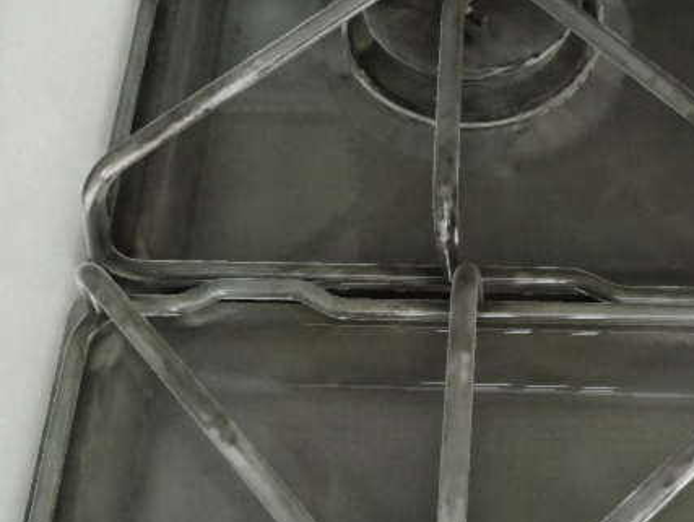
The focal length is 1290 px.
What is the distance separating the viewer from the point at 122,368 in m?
0.373

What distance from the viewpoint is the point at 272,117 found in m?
0.427

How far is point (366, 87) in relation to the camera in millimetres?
420

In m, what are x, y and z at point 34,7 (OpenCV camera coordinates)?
(-0.103, -0.084, 0.423)

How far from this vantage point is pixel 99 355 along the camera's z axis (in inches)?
14.44

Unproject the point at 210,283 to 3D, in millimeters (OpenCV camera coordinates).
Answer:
(-39, 6, 367)

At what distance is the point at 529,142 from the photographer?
410mm

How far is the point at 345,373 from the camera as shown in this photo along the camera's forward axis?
37.4cm

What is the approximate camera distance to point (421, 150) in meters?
0.414

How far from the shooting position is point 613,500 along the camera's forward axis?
0.354 meters
